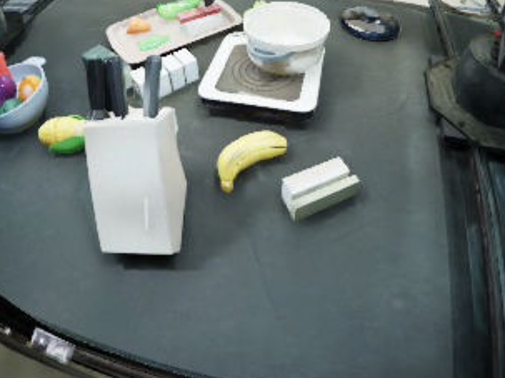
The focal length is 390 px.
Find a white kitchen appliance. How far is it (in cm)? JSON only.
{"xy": [235, 74], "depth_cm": 50.9}
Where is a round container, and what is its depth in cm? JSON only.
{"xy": [274, 24], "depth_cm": 55.8}
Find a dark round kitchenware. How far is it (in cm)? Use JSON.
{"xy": [374, 25], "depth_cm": 65.4}
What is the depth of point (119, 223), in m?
0.32
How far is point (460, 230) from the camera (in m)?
0.40
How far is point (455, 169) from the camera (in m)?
0.46
